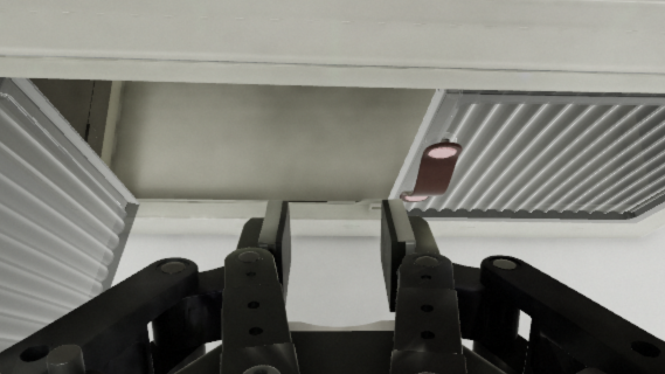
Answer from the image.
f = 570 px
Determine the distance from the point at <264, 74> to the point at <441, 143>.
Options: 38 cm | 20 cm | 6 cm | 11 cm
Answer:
11 cm
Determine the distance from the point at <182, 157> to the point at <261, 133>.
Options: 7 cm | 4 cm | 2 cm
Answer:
7 cm
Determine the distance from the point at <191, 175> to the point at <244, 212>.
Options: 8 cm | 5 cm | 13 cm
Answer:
8 cm
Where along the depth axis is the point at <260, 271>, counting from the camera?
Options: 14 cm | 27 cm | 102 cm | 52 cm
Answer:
14 cm
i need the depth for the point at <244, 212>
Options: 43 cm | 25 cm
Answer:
43 cm
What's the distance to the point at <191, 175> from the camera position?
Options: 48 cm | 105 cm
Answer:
48 cm
